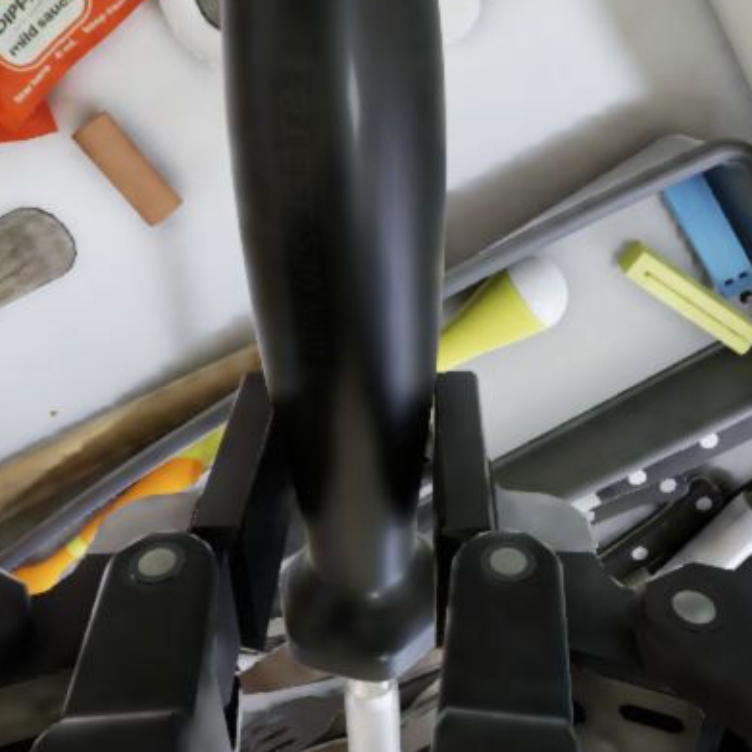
How far sideways must you move the gripper to be aligned with the cork?
3.7 inches to the left
What horizontal-and-vertical displacement aligns the gripper with the red packet at (22,27)?
4.9 inches to the left; 1.2 inches up
Along the gripper's pointing direction, how far is the fingertip plane from the cork?
7.1 inches
Still short of the red packet at (22,27) after the jaws advance 10 inches straight ahead?
no
